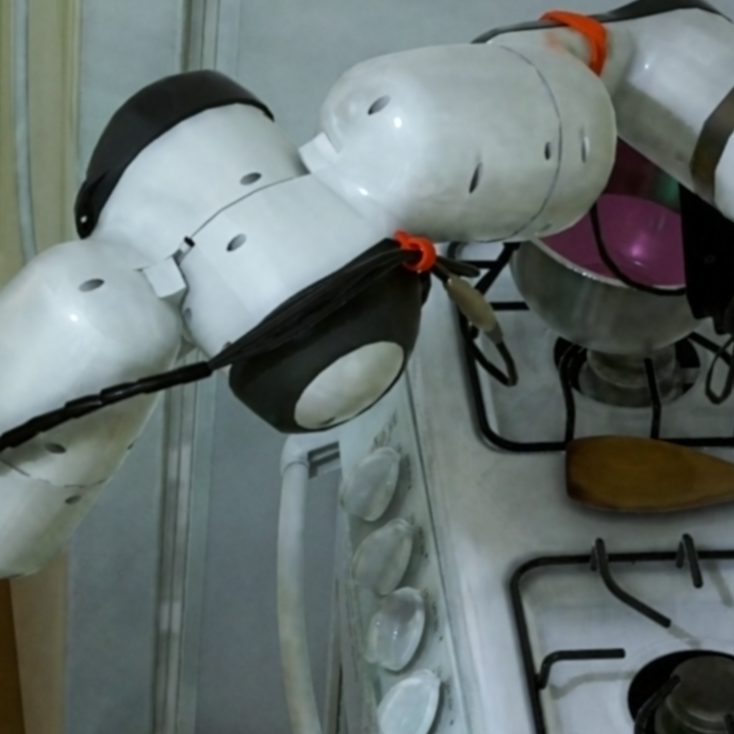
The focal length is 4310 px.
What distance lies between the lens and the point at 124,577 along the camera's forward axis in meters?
3.290

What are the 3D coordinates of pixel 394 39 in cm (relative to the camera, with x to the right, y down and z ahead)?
(1.9, -22.7, 298.7)

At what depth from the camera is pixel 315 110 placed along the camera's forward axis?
3.019 metres

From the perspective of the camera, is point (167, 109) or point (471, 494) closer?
point (167, 109)

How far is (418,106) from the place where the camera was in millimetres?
2287

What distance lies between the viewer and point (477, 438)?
112.45 inches

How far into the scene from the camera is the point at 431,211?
230.6cm

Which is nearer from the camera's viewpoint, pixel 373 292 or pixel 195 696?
pixel 373 292

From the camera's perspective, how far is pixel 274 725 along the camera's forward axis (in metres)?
3.424

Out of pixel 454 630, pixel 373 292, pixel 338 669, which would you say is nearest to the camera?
pixel 373 292

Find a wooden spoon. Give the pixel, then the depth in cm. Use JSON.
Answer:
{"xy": [617, 465], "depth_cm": 283.5}

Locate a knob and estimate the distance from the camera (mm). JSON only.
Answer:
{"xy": [386, 551], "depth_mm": 2835}

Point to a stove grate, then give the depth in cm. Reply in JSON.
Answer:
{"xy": [471, 358], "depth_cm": 291.4}

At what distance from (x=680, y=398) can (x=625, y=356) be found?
0.157 feet

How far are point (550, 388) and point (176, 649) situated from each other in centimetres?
54.6

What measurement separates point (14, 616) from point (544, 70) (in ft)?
5.589

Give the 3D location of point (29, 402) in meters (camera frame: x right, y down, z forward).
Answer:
(-0.178, 0.019, 2.270)

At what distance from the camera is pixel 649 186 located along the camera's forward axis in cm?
294.8

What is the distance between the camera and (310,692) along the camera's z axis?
2892mm

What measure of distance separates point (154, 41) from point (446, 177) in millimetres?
697
